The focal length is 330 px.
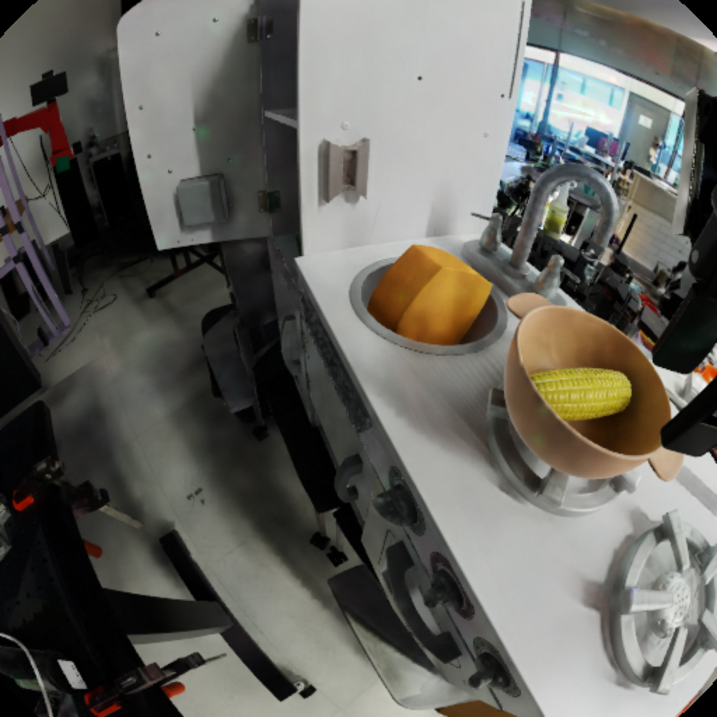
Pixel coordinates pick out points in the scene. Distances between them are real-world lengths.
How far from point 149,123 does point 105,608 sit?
0.698 m

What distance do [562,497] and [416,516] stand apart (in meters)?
0.102

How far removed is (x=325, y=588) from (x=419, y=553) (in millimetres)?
812

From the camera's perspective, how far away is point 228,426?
3.878ft

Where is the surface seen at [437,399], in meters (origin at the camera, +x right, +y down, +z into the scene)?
(0.059, 0.031, 0.241)

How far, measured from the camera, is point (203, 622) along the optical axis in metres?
0.515

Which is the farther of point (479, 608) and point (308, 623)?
point (308, 623)

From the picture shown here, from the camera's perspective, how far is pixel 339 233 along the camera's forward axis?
0.374 meters

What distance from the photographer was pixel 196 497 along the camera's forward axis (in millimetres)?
980

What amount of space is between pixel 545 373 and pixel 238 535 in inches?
41.50

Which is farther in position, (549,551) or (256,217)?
(256,217)

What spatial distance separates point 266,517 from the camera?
38.13 inches

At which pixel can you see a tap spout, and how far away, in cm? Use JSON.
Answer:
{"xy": [601, 233], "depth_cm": 26.6}

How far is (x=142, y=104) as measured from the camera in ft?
1.178

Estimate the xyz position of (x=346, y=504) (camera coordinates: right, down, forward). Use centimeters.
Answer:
(-2.5, 30.2, 63.9)

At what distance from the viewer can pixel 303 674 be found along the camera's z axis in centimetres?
63.5

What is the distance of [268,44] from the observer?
332mm

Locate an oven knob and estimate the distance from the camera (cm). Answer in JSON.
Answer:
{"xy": [388, 503], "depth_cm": 22.8}

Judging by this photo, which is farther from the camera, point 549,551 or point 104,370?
point 104,370
